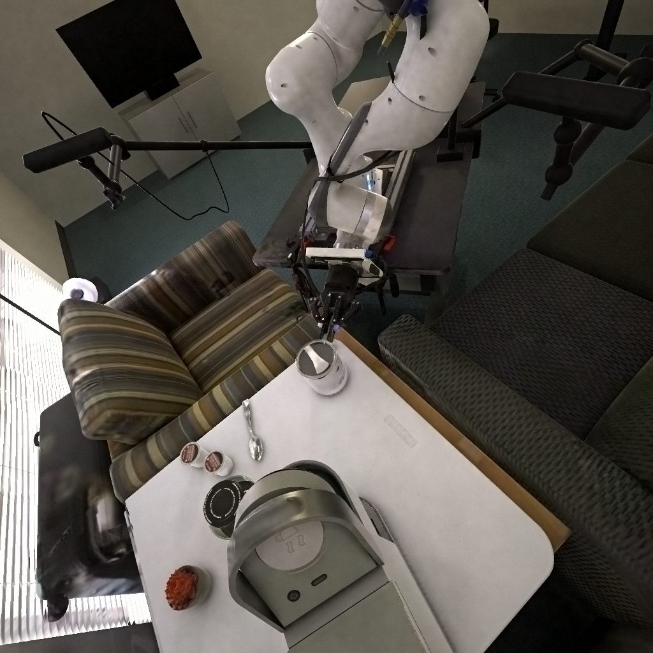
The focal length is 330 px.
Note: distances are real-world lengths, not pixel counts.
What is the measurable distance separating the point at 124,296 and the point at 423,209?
1123 mm

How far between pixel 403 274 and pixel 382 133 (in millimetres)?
1312

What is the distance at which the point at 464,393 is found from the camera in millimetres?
729

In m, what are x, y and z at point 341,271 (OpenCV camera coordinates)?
(0.034, -0.122, 0.750)

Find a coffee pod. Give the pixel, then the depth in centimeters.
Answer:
(213, 460), 69.3 centimeters

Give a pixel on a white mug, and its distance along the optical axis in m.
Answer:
[325,384], 0.706 m

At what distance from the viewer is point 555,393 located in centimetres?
85.7

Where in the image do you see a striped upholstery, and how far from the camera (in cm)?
(136, 400), 88.5 cm

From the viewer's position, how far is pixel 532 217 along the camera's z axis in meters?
1.79

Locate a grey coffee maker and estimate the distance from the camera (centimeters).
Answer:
(312, 564), 29.9 centimeters

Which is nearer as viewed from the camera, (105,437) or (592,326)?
(105,437)

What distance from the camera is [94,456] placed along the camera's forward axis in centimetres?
108.1

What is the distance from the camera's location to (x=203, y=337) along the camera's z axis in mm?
1326

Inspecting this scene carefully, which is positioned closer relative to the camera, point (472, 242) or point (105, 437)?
point (105, 437)

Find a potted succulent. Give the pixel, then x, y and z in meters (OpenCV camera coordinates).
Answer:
(183, 589), at (-0.235, 0.434, 0.553)

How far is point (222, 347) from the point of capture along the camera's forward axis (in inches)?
49.76

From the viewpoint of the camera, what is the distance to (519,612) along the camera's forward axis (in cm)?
95.7

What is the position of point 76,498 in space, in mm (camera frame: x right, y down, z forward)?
(-749, 517, 1004)

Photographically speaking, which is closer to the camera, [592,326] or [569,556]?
[569,556]

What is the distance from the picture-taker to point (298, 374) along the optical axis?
81.4cm

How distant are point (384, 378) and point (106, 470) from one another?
939 millimetres

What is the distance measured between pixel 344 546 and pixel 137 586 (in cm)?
122.9
